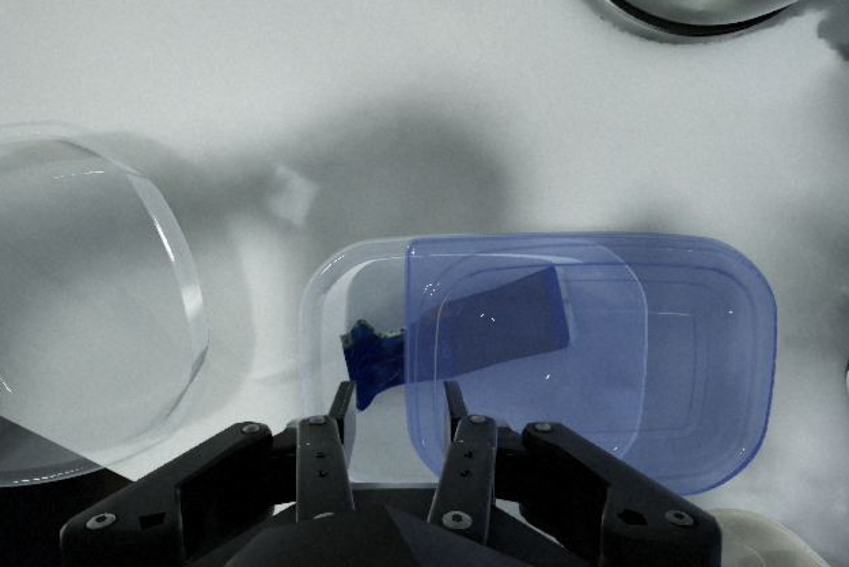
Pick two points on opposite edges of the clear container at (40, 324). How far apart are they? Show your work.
Physical size ≈ 17.1 cm
Opposite edges: (48, 119), (48, 481)
Apparent size = 481 - 119 = 362 px
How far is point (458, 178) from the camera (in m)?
0.289
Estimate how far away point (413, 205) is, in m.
0.290
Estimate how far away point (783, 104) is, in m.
0.285
